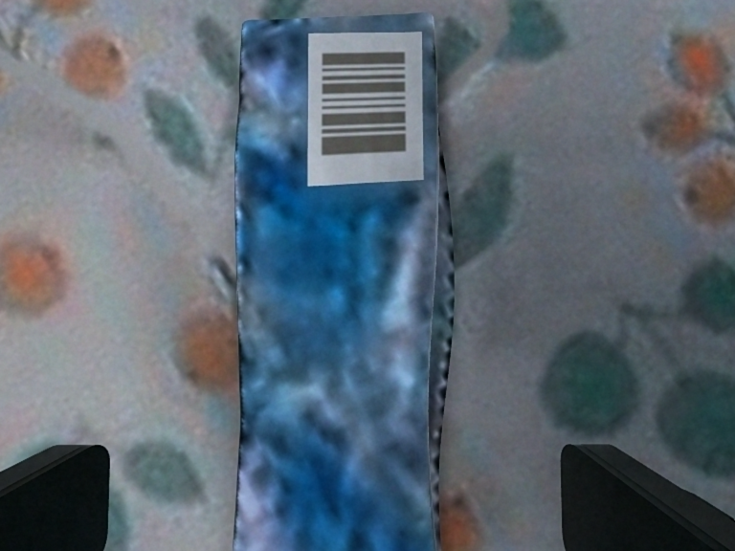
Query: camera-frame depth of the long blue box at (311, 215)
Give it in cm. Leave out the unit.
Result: 8.3
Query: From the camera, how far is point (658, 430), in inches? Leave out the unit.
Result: 4.0
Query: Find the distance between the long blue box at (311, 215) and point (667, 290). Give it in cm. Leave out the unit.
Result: 10.8
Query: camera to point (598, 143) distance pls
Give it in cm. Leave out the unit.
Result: 10.5
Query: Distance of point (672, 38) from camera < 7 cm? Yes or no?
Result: No
